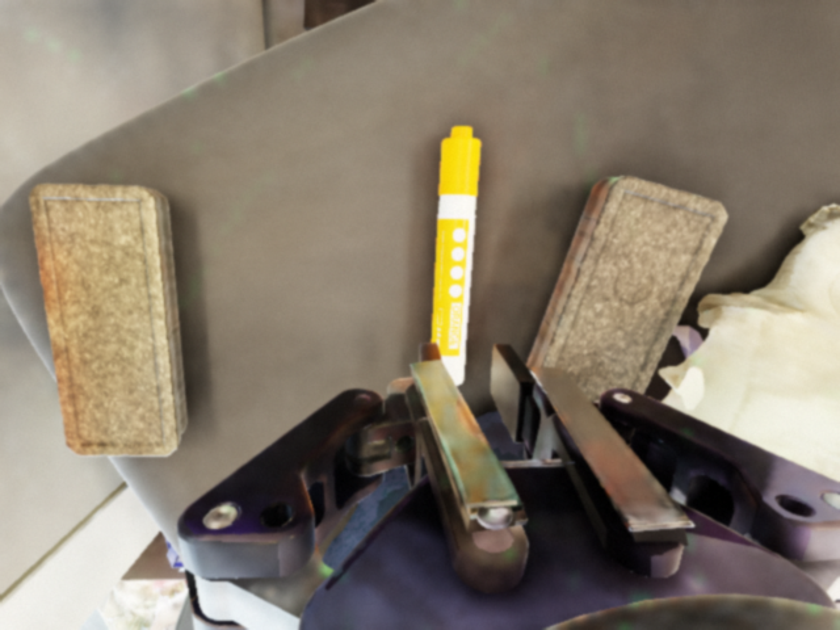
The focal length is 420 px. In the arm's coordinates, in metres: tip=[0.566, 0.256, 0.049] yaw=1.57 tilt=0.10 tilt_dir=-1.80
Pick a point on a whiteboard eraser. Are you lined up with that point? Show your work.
Whiteboard eraser: pixel (79, 240)
Spot straight below the gripper: (459, 335)
Offset right in the image ≈ -0.168 m
Offset up in the image ≈ 0.043 m
Image right, in the arm's axes = (cos(yaw), sin(yaw)) = (cos(1.57), sin(1.57)) = (0.001, 1.000)
Image up, in the arm's axes = (-sin(yaw), cos(yaw)) = (-1.000, 0.001)
Move = offset right × image right + offset up × image up = -0.168 × (0.001, 1.000) + 0.043 × (-1.000, 0.001) = (-0.043, -0.168) m
Target = tip + move = (0.566, 0.256) + (-0.043, -0.168) = (0.523, 0.088) m
Length of the move = √((-0.043)² + (-0.168)²) = 0.173 m
Lined up (within 0.02 m)? 0.173 ≥ 0.02, so no
